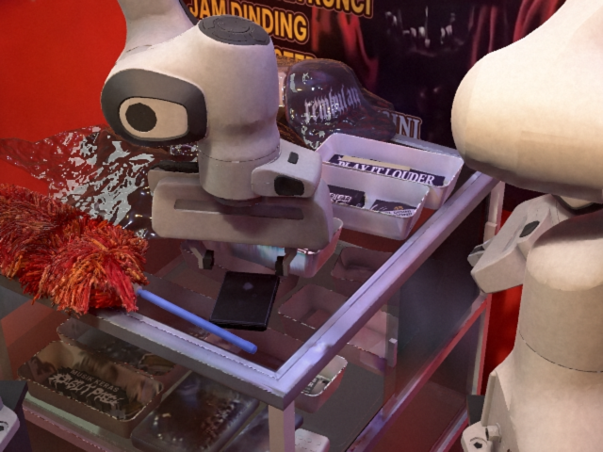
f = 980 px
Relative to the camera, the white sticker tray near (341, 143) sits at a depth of 1.4 meters.
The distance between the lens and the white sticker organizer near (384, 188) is 1.3 meters.
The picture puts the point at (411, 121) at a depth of 1.6 meters.
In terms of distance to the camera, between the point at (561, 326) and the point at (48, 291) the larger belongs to the point at (48, 291).
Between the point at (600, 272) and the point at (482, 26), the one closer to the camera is the point at (600, 272).
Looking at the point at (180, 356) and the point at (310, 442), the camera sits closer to the point at (180, 356).
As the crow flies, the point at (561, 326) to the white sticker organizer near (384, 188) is 0.5 meters.
